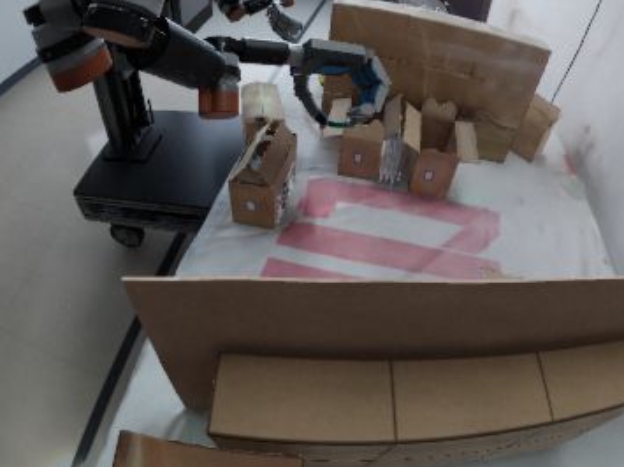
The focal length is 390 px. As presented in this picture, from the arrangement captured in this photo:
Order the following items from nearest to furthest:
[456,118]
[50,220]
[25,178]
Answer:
[456,118], [50,220], [25,178]

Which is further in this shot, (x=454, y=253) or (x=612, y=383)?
(x=454, y=253)

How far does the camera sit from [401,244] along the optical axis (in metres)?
0.953

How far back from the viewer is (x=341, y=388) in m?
0.439

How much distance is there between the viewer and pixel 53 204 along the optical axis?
1.599 meters

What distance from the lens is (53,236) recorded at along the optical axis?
58.27 inches

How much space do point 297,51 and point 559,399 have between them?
68.9 centimetres

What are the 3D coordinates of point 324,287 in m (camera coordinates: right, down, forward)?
(0.012, 0.052, 0.377)

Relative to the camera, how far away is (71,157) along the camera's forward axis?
1.828 meters

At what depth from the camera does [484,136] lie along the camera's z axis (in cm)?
113.3

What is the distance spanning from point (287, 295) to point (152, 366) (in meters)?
0.486

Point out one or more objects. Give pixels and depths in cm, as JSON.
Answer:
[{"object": "small cardboard box", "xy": [264, 213], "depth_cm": 92.0}]

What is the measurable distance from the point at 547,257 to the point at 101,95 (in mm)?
1447

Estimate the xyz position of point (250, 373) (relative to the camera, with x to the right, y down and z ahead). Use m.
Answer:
(-0.073, 0.167, 0.446)

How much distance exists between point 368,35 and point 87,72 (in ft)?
2.442

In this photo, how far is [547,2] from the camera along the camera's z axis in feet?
4.646

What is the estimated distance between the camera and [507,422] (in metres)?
0.406

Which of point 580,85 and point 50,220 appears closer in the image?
point 580,85
